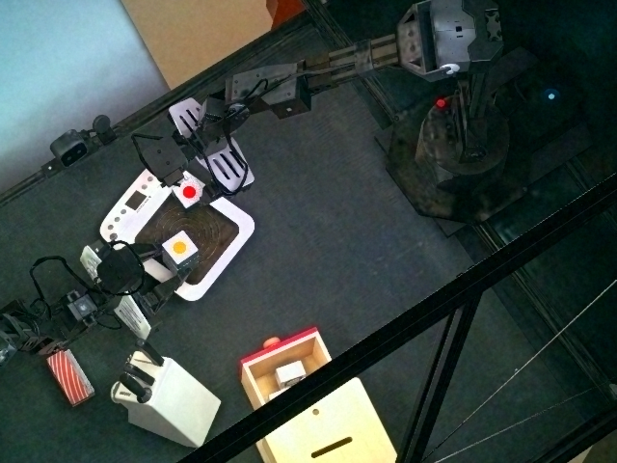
Operator: Need depth of the toy kitchen knife at 149,380 from the camera. In metres, please. Use a full sentence.
Robot: In this image, the depth of the toy kitchen knife at 149,380 is roughly 3.27 meters.
Operator: For the log: distance between the sushi slice at 183,254 and the spot at 256,204, in metres? Use a full sentence.
Robot: The sushi slice at 183,254 and the spot at 256,204 sit about 0.18 meters from each other.
Operator: How much distance separates the camera from the spot at 66,297, in metres? Use a full sentence.
Robot: The camera sees the spot at 66,297 at a depth of 3.31 meters.
Operator: So how far is the spot at 585,365 from the toy kitchen knife at 149,380, in metres? Use a full sentence.
Robot: Measured point to point, the spot at 585,365 and the toy kitchen knife at 149,380 are 0.62 meters apart.
Operator: Guess how far the sushi slice at 183,254 is from the lens. In metres, please. Use a full sentence.
Robot: From where the picture was taken, the sushi slice at 183,254 is about 3.38 meters away.
Operator: dist the spot at 66,297 to the spot at 575,413, in metres? Use a full sentence.
Robot: The straight-line distance between the spot at 66,297 and the spot at 575,413 is 0.73 meters.
Operator: What's the distance from my viewpoint to the spot at 256,204, in metres? Use a full sentence.
Robot: In camera coordinates, the spot at 256,204 has a depth of 3.52 meters.
Operator: distance from the spot at 590,46 to the spot at 7,288, in metres? Use a full sentence.
Robot: The distance separating the spot at 590,46 and the spot at 7,288 is roughly 0.88 meters.
